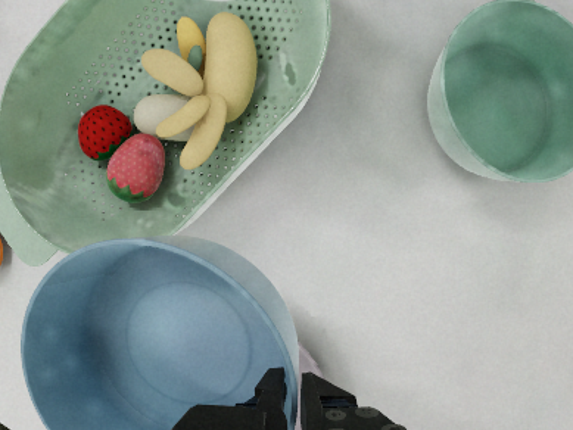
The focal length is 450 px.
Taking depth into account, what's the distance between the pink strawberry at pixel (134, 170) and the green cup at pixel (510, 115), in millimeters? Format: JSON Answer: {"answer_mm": 299}
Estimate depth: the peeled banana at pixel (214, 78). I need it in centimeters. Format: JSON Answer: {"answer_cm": 31.6}
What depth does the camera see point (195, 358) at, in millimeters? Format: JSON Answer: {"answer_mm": 205}
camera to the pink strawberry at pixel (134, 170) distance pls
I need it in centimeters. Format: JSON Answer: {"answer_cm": 32.3}
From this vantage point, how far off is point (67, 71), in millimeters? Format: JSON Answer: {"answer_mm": 326}
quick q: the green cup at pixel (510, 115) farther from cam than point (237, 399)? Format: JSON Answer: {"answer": true}
